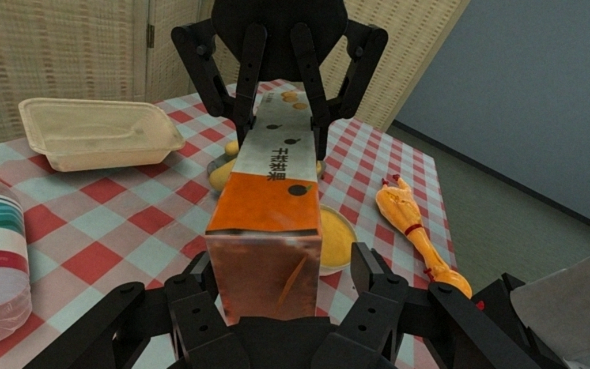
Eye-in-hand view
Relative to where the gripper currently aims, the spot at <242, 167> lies 2.7 cm left and 5.2 cm up.
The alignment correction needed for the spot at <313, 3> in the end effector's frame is 1.4 cm right and 14.5 cm up.
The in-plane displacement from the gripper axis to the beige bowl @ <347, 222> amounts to 8.5 cm right and 6.8 cm down.
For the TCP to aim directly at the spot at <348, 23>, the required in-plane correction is 3.7 cm right and 13.8 cm up.
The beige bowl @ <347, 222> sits 27.0 cm from the gripper's fingertips.
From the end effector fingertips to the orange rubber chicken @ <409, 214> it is 41.4 cm.
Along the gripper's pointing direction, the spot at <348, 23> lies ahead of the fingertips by 3.5 cm.
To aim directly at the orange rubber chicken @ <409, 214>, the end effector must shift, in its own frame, down.
